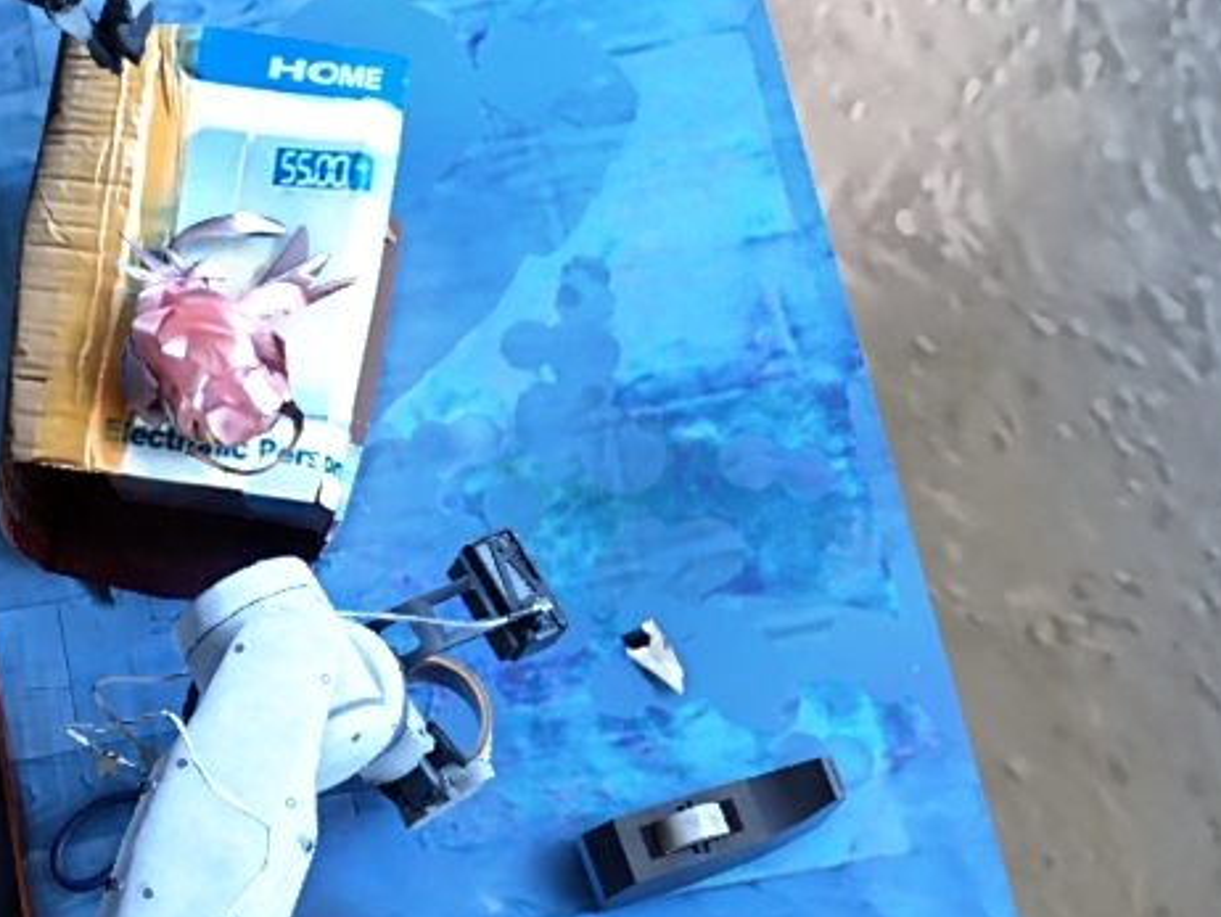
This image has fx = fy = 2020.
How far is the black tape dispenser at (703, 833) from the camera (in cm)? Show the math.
Actual span ≈ 16.2 cm
Endpoints: (589, 872), (845, 787)
Span in pixels = √((845 - 589)² + (872 - 787)²) = 270 px
Distance = focal length × actual span / span in pixels = 2020 × 16.2 / 270 = 121.2 cm
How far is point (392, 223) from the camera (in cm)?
139.5
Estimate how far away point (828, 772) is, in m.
1.220
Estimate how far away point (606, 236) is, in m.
1.393
